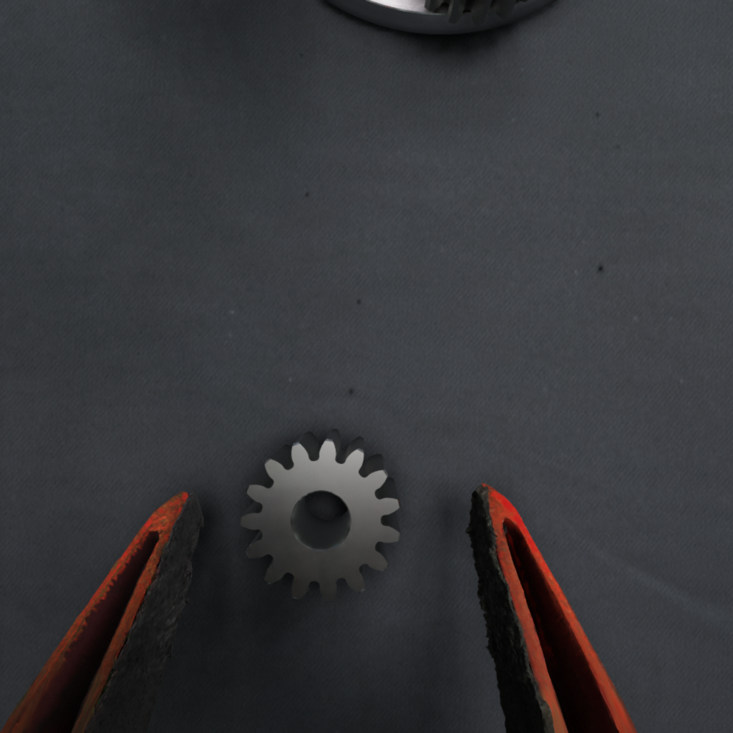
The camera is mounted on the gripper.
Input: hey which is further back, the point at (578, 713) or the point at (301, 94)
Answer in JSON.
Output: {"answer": "point at (301, 94)"}
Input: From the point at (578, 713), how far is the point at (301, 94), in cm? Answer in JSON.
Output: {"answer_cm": 17.5}
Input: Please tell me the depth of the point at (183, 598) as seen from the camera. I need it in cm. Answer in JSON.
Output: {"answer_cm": 10.2}
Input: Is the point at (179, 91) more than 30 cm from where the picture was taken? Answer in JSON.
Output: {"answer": false}
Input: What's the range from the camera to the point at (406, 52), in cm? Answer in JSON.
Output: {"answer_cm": 14.5}
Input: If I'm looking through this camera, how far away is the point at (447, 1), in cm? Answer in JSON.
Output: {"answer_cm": 13.5}
